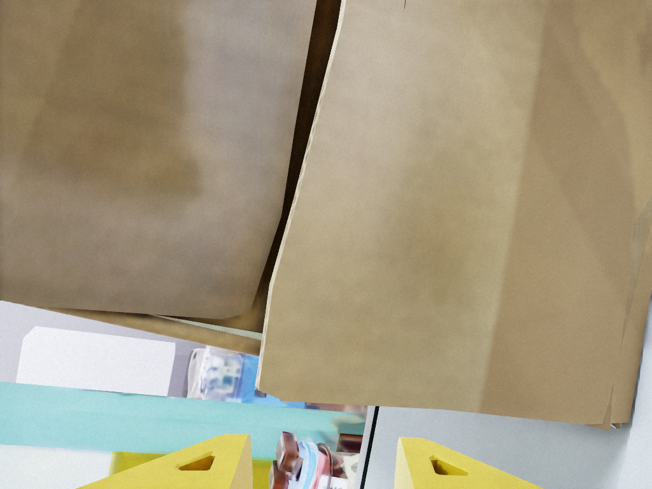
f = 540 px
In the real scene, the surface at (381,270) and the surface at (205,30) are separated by 6 cm, point to point.
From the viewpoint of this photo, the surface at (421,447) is 8 cm away.
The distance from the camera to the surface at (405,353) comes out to 12 cm.
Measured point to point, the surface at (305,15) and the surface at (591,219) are 9 cm apart.
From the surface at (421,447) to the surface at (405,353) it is 4 cm.
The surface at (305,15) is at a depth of 12 cm.
